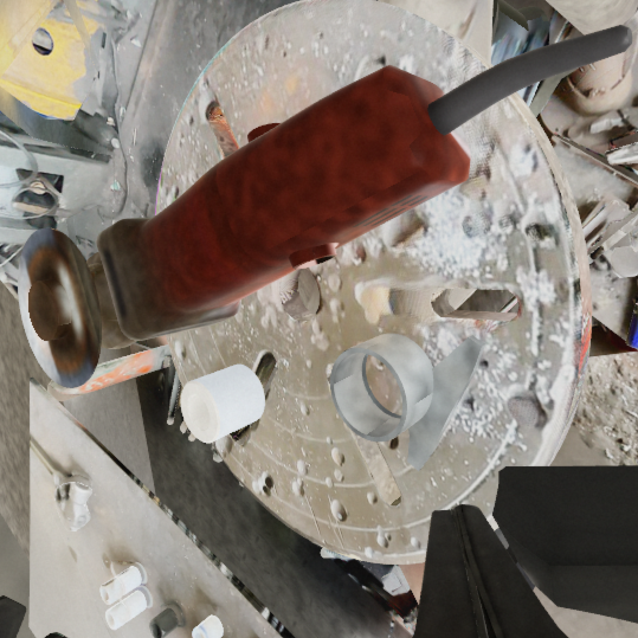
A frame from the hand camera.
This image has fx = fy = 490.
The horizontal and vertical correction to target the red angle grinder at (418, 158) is 0 centimeters left and 6 centimeters up.
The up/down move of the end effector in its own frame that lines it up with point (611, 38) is 9 centimeters up.
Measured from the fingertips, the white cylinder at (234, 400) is 19 centimeters away.
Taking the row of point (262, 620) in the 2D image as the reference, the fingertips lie above it.
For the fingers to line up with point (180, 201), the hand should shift 10 centimeters left.
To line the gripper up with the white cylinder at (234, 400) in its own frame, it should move 10 centimeters left and 7 centimeters down.
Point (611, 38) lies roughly 12 centimeters from the fingertips.
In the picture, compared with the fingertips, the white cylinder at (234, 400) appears higher.
